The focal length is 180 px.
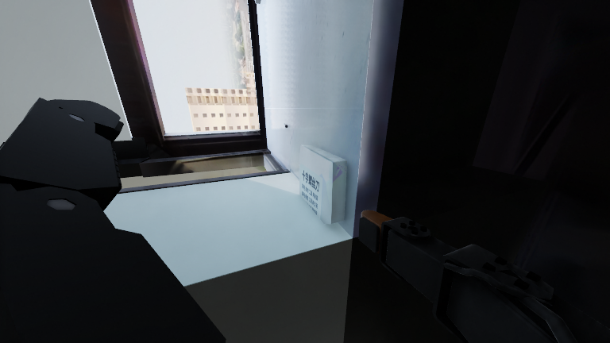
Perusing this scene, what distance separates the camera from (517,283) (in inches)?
2.81

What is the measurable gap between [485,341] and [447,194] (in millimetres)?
377

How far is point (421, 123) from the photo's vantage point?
17.46 inches

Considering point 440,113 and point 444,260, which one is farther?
point 440,113

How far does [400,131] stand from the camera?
427 millimetres

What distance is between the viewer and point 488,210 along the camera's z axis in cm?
36.6

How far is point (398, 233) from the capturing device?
0.122m

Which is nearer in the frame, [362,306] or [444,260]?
[444,260]

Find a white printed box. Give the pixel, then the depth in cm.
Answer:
(322,168), 26.0 cm

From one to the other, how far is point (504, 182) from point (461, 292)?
21.36 inches

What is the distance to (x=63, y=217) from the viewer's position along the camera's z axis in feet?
0.115

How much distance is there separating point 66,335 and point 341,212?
25.1 cm

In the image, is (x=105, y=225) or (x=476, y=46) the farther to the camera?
(x=476, y=46)

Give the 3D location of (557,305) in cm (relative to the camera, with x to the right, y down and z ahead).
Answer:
(9.6, 5.1, 6.8)

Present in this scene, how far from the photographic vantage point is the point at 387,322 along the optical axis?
352 millimetres

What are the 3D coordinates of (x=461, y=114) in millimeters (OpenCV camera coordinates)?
(425, -154, 486)

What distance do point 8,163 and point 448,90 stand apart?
0.614 m

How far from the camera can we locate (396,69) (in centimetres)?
37.5
